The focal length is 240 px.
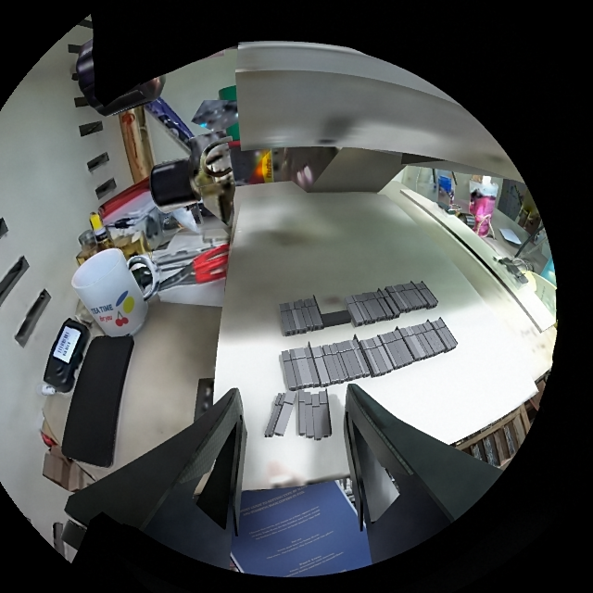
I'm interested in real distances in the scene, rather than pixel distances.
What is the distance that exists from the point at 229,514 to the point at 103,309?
0.275m

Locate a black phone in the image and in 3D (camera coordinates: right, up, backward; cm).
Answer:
[111, 364], at (-22.5, -8.3, -22.4)

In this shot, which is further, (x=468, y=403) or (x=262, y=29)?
(x=468, y=403)

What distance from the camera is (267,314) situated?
15.7 centimetres

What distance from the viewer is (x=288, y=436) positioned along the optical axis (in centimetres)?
10.1

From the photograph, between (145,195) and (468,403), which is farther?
(145,195)

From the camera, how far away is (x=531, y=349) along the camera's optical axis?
126mm

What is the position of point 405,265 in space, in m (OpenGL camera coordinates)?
(0.096, 0.027, -0.196)

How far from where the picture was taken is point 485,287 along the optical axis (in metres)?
0.180

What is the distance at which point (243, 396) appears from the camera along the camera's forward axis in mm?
116

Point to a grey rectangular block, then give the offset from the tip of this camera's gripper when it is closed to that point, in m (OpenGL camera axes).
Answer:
[316, 408], offset (0.011, -0.008, -0.008)

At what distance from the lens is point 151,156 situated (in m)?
0.449

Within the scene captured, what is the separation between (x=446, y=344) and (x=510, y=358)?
6.4 centimetres

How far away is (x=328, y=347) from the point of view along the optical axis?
130mm

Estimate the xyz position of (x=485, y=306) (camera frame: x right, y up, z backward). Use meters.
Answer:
(0.158, -0.008, -0.159)

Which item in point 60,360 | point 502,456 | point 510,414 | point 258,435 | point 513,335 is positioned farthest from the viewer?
point 510,414

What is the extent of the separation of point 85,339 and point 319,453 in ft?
1.092

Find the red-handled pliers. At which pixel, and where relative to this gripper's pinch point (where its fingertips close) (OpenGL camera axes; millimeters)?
(174,281), offset (-185, 68, -239)

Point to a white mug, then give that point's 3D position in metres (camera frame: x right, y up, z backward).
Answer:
(123, 302), at (-0.214, -0.007, -0.246)

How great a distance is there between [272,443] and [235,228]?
0.216 metres

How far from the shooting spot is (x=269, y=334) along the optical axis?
14.5 cm
